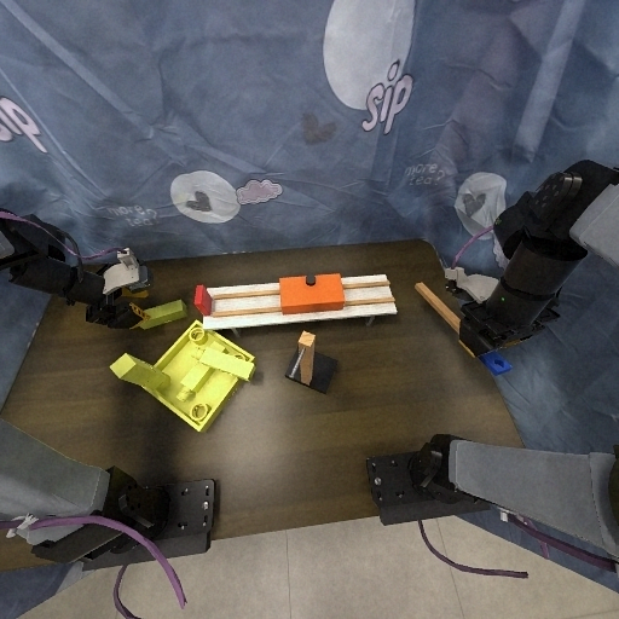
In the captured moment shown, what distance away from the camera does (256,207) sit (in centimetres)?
53.6

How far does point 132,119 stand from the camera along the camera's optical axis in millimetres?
345

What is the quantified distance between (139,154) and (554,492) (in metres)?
0.624

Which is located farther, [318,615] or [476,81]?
[318,615]

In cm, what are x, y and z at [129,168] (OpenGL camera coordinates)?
(-29.5, 23.1, -40.6)

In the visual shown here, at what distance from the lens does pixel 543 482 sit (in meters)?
0.194

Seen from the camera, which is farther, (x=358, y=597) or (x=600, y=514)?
(x=358, y=597)

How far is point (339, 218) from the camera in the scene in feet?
1.980

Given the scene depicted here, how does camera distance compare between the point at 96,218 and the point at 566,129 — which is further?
the point at 96,218

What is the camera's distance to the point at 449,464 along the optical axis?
31.0 cm

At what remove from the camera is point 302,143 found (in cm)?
41.9

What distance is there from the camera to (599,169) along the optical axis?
0.678 feet

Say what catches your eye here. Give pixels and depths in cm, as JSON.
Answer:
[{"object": "yellow table leg", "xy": [226, 364], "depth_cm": 47.2}, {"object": "post", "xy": [304, 370], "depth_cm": 40.6}]

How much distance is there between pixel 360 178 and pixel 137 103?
367 mm

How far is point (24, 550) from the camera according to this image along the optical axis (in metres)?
0.389

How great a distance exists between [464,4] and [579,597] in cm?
172.6

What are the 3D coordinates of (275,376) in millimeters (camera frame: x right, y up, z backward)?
(-73, -142, -523)

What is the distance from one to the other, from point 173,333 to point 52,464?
0.331 m
